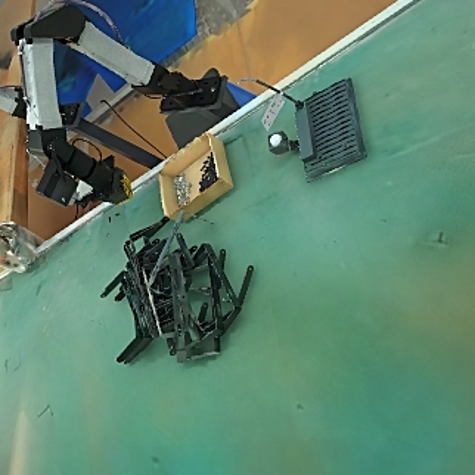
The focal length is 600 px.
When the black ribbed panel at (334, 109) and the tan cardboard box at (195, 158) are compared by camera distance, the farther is the tan cardboard box.
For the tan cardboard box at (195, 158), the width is 0.6 feet.
